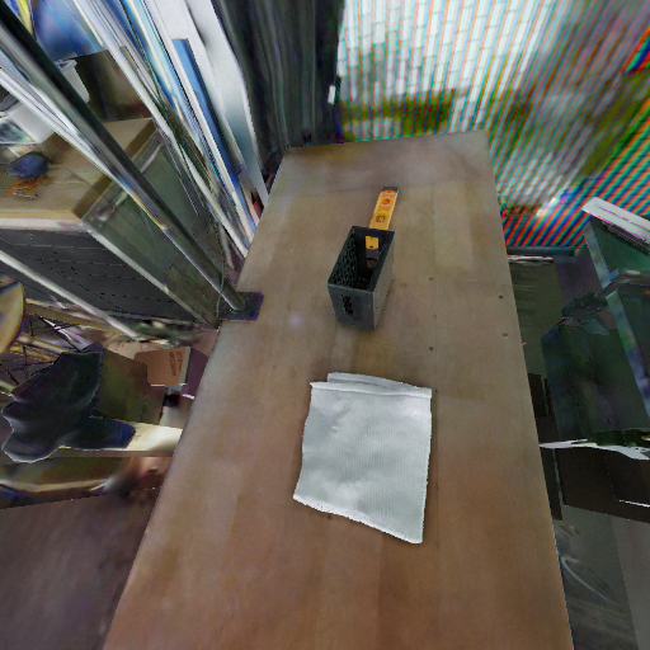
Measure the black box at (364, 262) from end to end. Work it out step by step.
True size ≈ 18.5 cm
Opposite edges: (345, 323), (376, 228)
Size in the image = sqrt((376 - 345)^2 + (323 - 228)^2) = 100 px
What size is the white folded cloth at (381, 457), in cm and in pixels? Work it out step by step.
True size ≈ 19.5 cm
Opposite edges: (302, 446), (427, 464)
Size in the image = sqrt((427 - 302)^2 + (464 - 446)^2) = 126 px
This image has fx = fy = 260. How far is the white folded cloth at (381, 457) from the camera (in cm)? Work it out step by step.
Depth = focal length * true size / size in the image = 260 * 19.5 / 126 = 40.2 cm
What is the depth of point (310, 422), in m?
0.458
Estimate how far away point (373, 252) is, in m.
0.591
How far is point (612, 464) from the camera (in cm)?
90.3
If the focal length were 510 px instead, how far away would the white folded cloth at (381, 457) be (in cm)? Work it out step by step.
Depth = focal length * true size / size in the image = 510 * 19.5 / 126 = 78.9 cm
